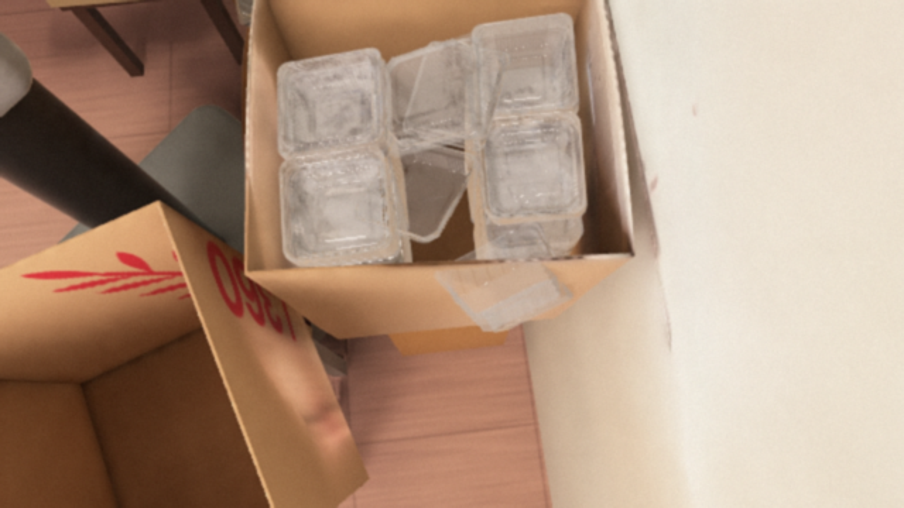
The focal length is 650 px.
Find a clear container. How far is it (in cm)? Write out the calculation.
Pixel: (418, 119)
Endpoints: (431, 45), (439, 146)
Apparent size = √((439 − 431)² + (146 − 45)²) = 101 px
Real size ≈ 9.1 cm
Depth = focal length × real size / apparent size = 650 × 9.1 / 101 = 58.6 cm
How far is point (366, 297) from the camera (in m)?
0.642
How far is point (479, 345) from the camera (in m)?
1.584
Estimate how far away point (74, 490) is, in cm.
76.2
